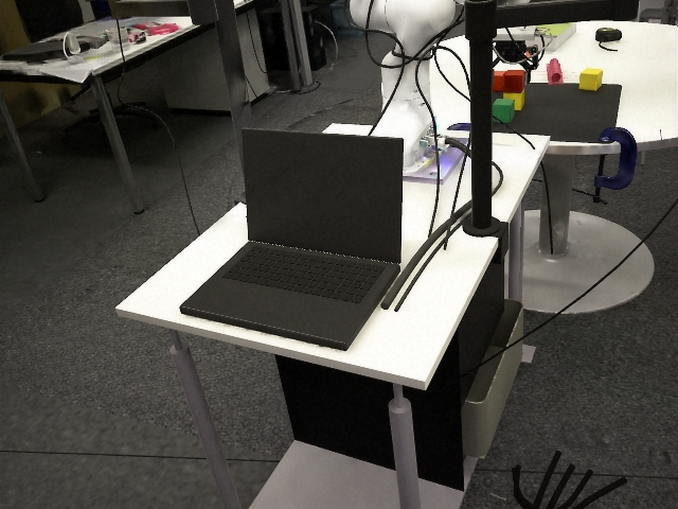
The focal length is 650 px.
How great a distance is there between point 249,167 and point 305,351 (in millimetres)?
412

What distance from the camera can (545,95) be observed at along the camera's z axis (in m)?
1.883

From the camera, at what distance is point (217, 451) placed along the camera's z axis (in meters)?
1.393

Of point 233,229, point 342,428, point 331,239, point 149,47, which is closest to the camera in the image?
point 331,239

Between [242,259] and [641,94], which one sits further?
[641,94]

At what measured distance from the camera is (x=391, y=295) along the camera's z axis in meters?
1.089

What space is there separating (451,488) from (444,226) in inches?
27.52

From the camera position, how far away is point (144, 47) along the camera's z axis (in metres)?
3.030

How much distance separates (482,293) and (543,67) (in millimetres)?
1024

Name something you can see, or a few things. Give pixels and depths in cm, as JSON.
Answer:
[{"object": "pink tube", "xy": [553, 77], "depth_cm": 199.3}, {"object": "black tape measure", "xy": [603, 35], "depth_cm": 223.9}, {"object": "blue clamp", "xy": [629, 142], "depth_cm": 154.3}, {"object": "yellow cube", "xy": [591, 82], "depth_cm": 185.9}, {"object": "laptop", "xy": [324, 308], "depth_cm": 107.5}]

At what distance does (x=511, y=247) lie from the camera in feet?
5.706

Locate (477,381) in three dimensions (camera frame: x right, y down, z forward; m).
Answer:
(0.371, 0.340, 1.732)

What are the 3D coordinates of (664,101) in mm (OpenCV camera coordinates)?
(886, -416, 1754)

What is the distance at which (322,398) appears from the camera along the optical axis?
5.278ft

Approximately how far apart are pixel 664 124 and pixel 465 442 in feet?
3.077

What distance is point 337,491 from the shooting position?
1604 millimetres

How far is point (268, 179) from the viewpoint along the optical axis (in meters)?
1.232

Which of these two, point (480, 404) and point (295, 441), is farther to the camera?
point (295, 441)
